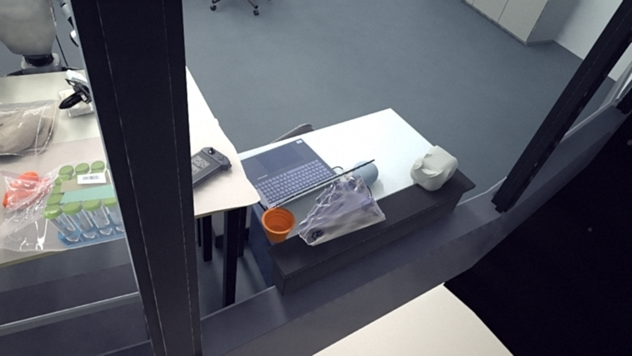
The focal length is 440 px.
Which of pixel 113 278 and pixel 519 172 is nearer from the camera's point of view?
pixel 113 278

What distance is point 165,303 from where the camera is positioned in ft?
3.172

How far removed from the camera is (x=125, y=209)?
0.726 metres

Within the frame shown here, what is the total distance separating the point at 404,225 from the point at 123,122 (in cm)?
124.7

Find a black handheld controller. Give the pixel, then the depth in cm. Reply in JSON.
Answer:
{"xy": [202, 167], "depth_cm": 133.0}

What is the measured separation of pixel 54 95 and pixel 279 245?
92.7 centimetres

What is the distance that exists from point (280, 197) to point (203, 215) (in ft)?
1.109

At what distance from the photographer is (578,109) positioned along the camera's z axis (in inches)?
60.40

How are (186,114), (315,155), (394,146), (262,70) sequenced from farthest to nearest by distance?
(262,70) > (394,146) > (315,155) > (186,114)

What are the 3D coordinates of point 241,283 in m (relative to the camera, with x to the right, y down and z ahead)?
(-0.337, 0.473, 1.965)

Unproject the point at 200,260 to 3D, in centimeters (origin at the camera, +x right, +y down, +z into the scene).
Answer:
(-53.1, 38.0, 201.5)

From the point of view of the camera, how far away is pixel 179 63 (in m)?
0.598

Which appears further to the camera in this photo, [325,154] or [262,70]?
[262,70]

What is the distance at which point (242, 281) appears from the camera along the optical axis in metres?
1.973

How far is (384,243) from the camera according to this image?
1678 mm

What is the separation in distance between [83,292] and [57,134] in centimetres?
59.4

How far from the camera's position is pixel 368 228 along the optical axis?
1509mm

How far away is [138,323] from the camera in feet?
5.050
